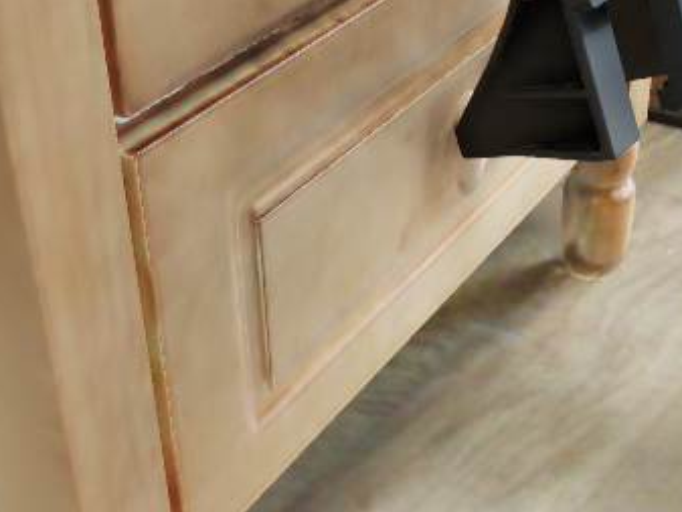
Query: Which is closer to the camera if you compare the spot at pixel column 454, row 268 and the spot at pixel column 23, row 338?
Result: The spot at pixel column 23, row 338.
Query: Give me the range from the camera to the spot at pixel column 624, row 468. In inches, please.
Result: Approx. 23.8 inches.
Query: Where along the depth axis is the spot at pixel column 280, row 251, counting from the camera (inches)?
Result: Approx. 15.7 inches.
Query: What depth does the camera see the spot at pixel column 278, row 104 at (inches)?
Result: Approx. 14.9 inches.
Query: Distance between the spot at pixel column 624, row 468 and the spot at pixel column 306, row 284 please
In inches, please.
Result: Approx. 10.1 inches.
